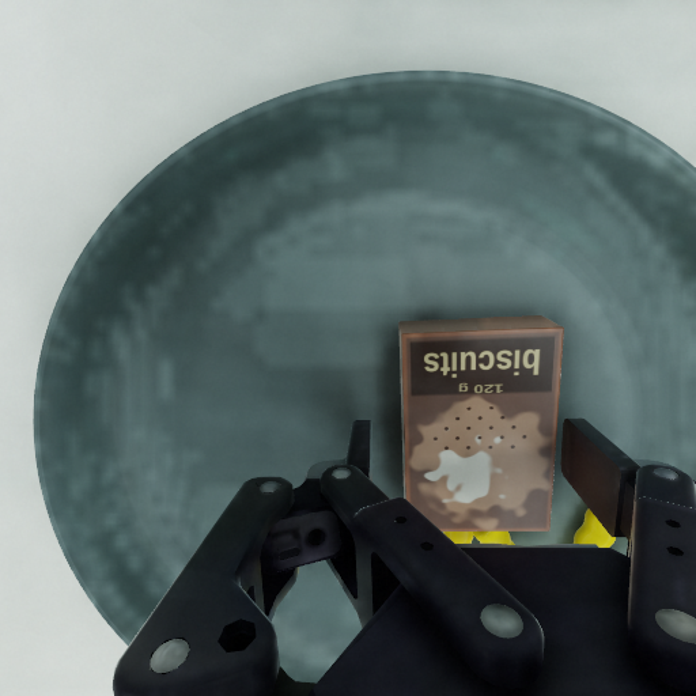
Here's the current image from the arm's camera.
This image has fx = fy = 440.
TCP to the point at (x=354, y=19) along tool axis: 0.008 m
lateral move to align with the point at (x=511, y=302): right: 0.016 m
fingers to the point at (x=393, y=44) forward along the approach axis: 0.009 m
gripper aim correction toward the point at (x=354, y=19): left: 0.041 m, up: 0.143 m
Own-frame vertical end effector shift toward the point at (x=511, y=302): up
